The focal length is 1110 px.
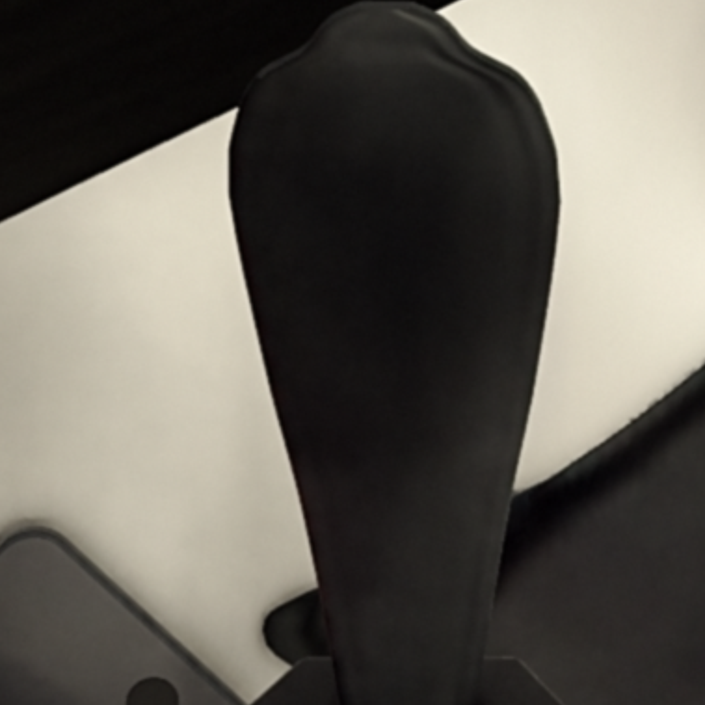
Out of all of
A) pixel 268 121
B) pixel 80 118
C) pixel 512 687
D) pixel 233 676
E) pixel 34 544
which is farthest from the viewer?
pixel 80 118

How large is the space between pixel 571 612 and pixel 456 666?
0.201 m

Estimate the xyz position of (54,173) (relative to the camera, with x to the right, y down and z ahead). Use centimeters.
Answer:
(-26.1, -15.7, 99.8)

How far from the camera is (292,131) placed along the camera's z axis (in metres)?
0.062

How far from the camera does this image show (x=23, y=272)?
26.6 centimetres

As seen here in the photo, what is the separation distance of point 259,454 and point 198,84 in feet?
2.593

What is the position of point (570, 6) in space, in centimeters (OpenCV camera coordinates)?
(5.7, -9.1, 28.6)

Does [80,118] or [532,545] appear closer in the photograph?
[532,545]

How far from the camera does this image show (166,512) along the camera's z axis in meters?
0.277

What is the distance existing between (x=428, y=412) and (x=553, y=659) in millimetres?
224

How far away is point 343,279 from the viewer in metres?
0.068

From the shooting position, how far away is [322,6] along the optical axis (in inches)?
40.53

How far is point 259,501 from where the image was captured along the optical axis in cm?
28.1

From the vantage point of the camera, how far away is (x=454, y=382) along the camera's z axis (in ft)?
0.234

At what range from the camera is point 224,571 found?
28.1 cm

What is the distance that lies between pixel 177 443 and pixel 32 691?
0.211ft

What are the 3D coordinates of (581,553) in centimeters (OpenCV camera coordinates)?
(5.7, 5.0, 27.8)

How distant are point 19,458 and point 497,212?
226mm

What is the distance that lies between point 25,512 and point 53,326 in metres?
0.044

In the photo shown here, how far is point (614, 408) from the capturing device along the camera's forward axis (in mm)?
297

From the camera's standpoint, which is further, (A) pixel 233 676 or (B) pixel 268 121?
(A) pixel 233 676

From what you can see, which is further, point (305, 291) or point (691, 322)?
point (691, 322)

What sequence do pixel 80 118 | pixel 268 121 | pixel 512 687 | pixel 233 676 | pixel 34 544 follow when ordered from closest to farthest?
pixel 268 121
pixel 512 687
pixel 34 544
pixel 233 676
pixel 80 118
